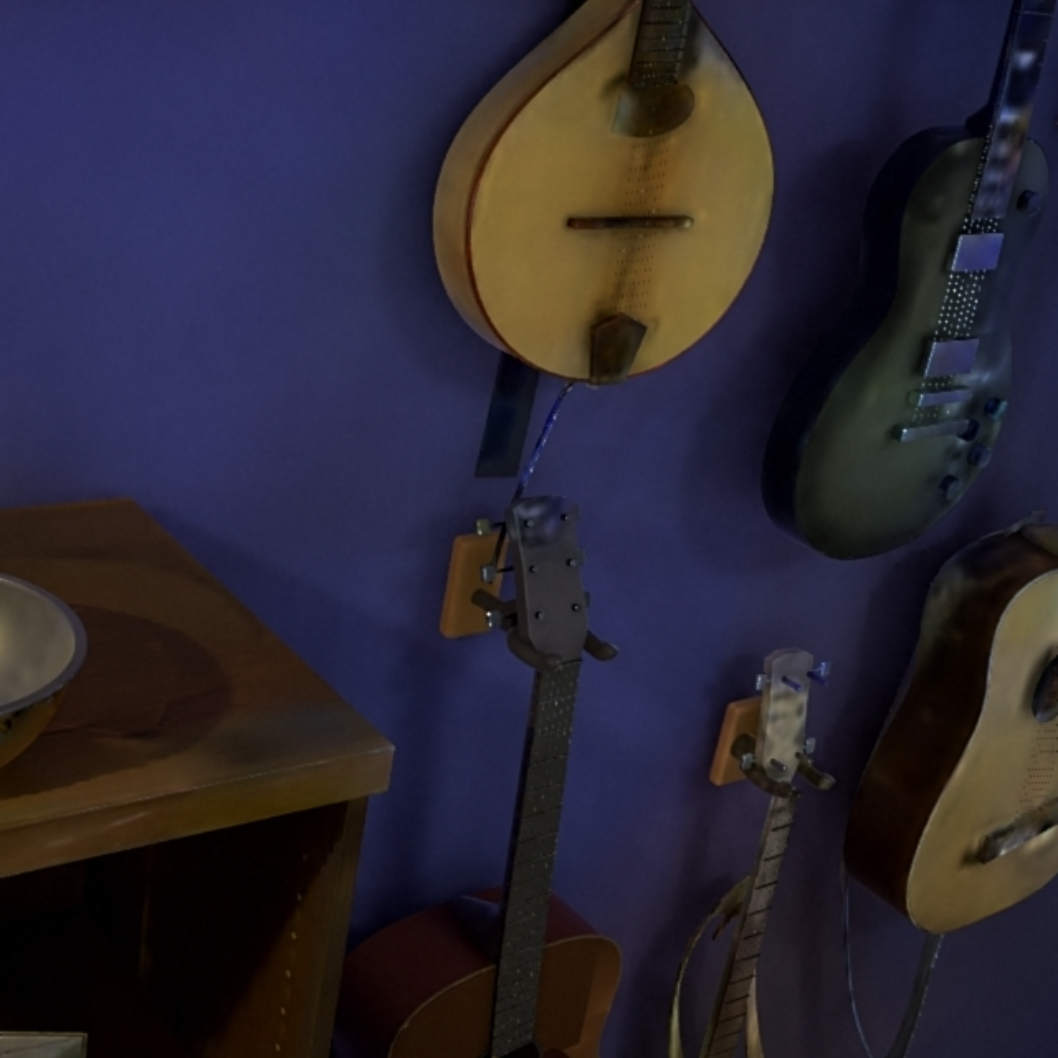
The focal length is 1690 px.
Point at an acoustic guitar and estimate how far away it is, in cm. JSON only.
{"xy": [531, 943], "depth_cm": 162.7}
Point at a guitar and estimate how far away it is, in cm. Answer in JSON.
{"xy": [929, 842], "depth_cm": 193.4}
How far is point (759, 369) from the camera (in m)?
1.742
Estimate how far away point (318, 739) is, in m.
1.047
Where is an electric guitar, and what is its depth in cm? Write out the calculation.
Location: (939, 319)
Opposite edges: (833, 558), (1047, 39)
Size in the image = sqrt((1047 - 833)**2 + (558 - 39)**2) = 561 px
Actual size ~ 53.2 cm
Depth = focal length * actual size / size in the image = 1690 * 53.2 / 561 = 160.3 cm
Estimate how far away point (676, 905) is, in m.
2.044
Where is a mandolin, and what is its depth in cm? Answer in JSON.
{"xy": [640, 187], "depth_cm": 142.3}
